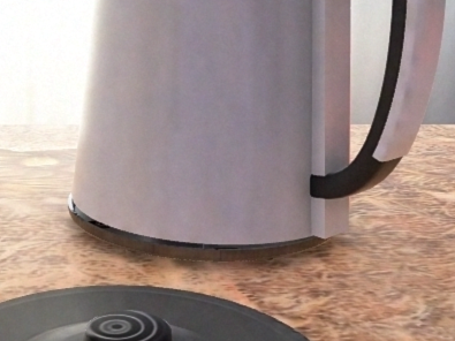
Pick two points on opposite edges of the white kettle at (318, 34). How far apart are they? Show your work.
Real size ≈ 17.2 cm
Edge pixels: (92, 9), (441, 49)
Size in the image = sqrt((441 - 92)^2 + (49 - 9)^2) = 351 px
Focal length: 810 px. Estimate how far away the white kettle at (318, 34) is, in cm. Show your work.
Depth = focal length * real size / size in the image = 810 * 17.2 / 351 = 39.7 cm
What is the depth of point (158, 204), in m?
0.408
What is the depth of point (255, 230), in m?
0.408
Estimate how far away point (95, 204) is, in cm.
43.4
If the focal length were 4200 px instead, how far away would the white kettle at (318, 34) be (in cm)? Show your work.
Depth = focal length * real size / size in the image = 4200 * 17.2 / 351 = 205.8 cm
